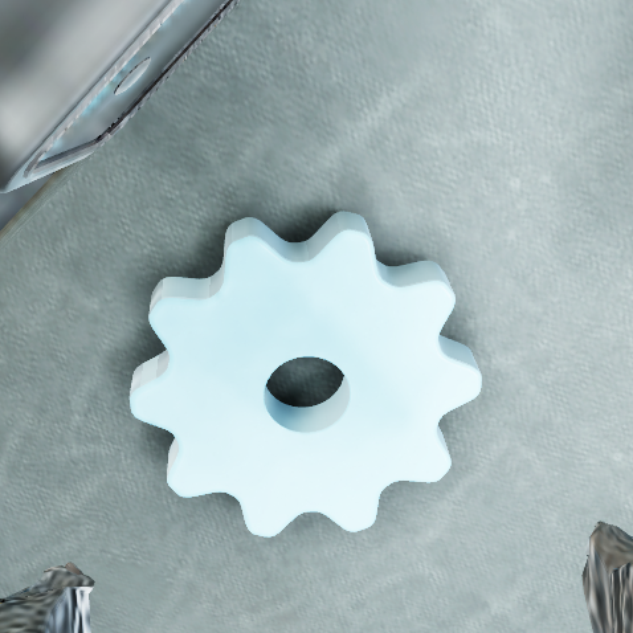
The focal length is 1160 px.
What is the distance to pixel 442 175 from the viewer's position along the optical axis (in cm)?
17.3

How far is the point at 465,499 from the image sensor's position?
0.641ft

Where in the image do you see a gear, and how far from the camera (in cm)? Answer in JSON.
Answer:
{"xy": [228, 399], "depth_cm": 17.4}

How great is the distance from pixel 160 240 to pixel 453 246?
44mm

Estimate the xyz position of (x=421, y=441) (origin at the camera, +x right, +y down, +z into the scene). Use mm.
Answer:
(16, 19, 179)

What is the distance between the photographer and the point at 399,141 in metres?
0.170

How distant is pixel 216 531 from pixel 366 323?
0.049 metres

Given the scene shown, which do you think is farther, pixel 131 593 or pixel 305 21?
pixel 131 593

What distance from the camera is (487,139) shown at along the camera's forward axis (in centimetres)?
17.1

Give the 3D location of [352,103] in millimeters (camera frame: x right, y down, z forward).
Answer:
(5, -30, 167)

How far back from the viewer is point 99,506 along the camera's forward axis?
0.627 ft

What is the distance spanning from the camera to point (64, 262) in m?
0.173

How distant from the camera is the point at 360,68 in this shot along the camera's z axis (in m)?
0.165

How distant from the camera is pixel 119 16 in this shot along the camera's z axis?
0.363 ft

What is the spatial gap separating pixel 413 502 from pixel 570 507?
0.027 metres

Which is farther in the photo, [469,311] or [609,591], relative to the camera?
[469,311]

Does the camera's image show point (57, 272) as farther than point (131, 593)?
No

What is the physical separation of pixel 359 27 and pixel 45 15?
0.062 metres
